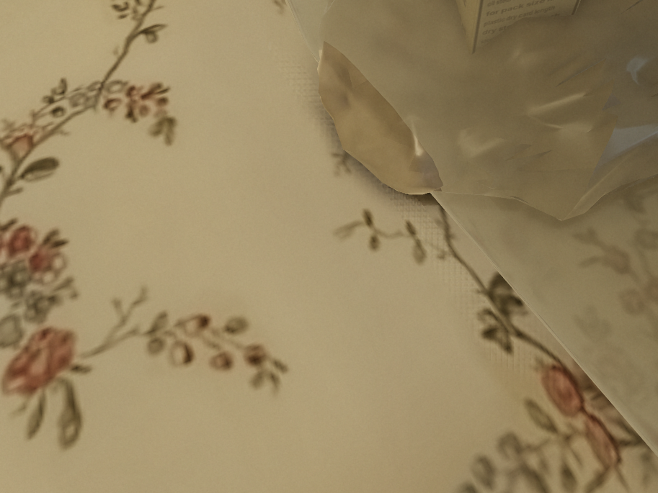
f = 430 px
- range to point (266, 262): 0.103 m
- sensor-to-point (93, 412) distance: 0.088 m
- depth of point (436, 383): 0.088 m
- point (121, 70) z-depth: 0.133 m
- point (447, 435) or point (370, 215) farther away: point (370, 215)
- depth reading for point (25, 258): 0.104 m
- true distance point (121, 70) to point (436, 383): 0.127 m
